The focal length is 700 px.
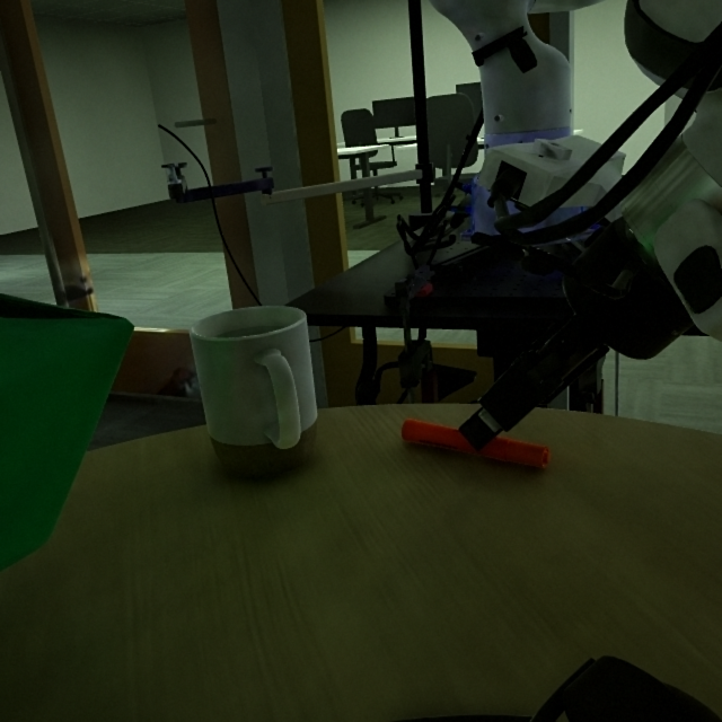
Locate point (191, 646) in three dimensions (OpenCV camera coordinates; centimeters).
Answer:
(-8.8, 14.8, 36.1)

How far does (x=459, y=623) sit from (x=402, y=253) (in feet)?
3.094

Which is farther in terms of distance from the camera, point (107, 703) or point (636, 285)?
point (636, 285)

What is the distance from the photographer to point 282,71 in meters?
2.121

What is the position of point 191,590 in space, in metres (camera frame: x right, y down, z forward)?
(-0.099, 0.134, 0.406)

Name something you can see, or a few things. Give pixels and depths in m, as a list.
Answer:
- mug (251,389): 0.497 m
- orange marker (413,426): 0.552 m

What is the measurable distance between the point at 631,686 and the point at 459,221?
2.999ft

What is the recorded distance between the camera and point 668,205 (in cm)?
35.3

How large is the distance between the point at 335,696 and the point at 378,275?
81.3 centimetres

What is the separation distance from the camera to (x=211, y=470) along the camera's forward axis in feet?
1.799

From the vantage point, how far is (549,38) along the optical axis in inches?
70.70

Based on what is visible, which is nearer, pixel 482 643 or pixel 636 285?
pixel 482 643

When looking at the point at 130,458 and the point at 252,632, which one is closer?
the point at 252,632

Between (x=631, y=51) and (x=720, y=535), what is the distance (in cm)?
28.3

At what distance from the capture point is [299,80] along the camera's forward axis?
6.934 feet

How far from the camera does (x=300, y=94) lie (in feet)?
6.977

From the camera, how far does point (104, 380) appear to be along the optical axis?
29.3cm

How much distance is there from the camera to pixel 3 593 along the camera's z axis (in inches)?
16.54
